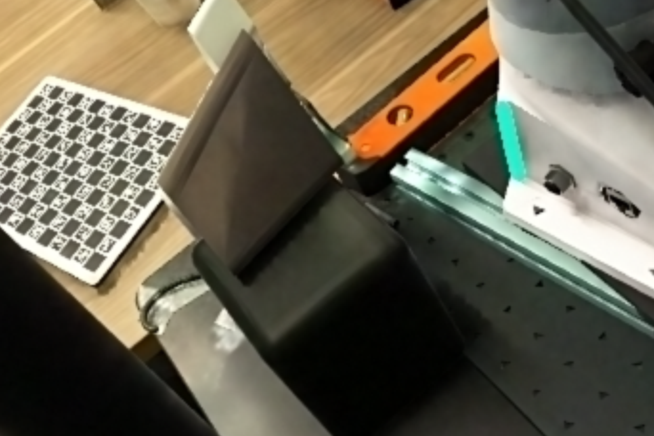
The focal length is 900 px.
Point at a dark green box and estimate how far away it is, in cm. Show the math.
Location: (381, 329)
Opposite edges: (202, 277), (336, 178)
Span in the image = √((336 - 202)² + (277 - 178)²) = 167 px
True span ≈ 9.7 cm
Depth = focal length × true span / span in the image = 900 × 9.7 / 167 = 52.3 cm
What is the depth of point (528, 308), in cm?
54.5
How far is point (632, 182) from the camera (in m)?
0.463
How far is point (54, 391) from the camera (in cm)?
17.7
